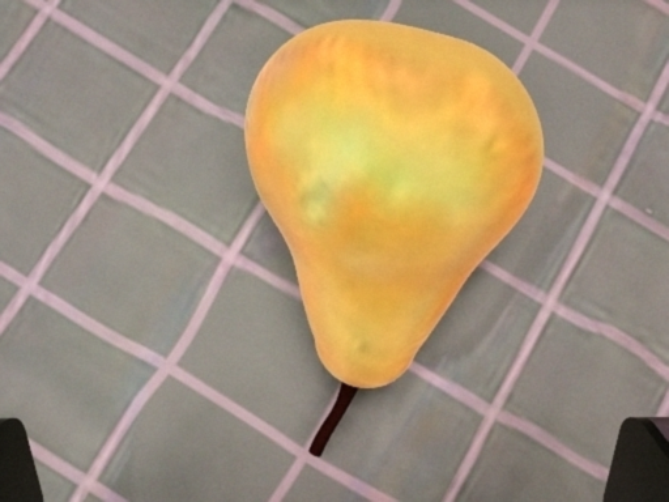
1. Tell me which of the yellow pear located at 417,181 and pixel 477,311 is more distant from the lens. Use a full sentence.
From the camera's viewpoint, the farther of the yellow pear located at 417,181 and pixel 477,311 is pixel 477,311.
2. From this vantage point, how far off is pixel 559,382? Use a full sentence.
The estimated depth of pixel 559,382 from the camera is 180 millimetres.
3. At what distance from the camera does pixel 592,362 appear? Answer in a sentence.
The distance from the camera to pixel 592,362 comes out to 182 millimetres.
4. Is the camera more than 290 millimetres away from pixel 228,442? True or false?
false
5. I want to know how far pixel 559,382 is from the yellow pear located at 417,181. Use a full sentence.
The Euclidean distance from pixel 559,382 to the yellow pear located at 417,181 measures 101 millimetres.
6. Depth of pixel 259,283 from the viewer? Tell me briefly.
Pixel 259,283 has a depth from the camera of 179 millimetres.
